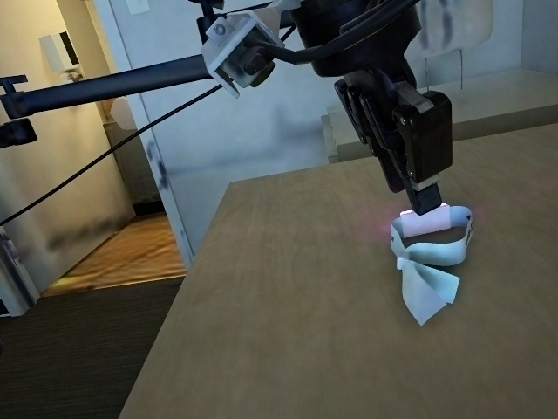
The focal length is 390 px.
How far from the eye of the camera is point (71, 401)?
4.159 ft

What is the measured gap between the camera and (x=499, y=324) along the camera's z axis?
0.232 metres

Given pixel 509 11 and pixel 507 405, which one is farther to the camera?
pixel 509 11

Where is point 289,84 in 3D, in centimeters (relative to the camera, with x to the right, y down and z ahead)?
(3.5, -43.3, 135.2)

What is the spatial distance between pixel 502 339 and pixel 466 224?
0.422ft

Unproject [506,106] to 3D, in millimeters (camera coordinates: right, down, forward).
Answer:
(446, -202, 764)

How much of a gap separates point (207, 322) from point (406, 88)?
211 mm

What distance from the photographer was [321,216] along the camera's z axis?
41.4cm

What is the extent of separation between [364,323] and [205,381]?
0.350 feet

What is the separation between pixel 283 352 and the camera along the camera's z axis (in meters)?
0.247

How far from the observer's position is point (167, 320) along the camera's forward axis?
302 mm

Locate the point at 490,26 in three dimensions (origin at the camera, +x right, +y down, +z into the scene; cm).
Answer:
(43.2, -37.3, 79.8)

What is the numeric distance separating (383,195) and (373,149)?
0.118 metres

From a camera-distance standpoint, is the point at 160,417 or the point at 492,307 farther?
the point at 492,307

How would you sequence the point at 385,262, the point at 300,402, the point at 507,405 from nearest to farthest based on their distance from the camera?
the point at 507,405, the point at 300,402, the point at 385,262

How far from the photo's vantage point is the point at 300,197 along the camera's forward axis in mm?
472

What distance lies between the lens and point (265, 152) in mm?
1457

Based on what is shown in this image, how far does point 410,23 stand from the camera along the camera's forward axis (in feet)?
0.765

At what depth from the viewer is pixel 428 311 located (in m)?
0.229

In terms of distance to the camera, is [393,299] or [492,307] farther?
[393,299]

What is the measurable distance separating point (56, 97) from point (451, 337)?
435 millimetres

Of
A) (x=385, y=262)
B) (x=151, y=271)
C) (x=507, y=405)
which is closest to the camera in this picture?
(x=507, y=405)

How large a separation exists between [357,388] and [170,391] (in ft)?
0.369
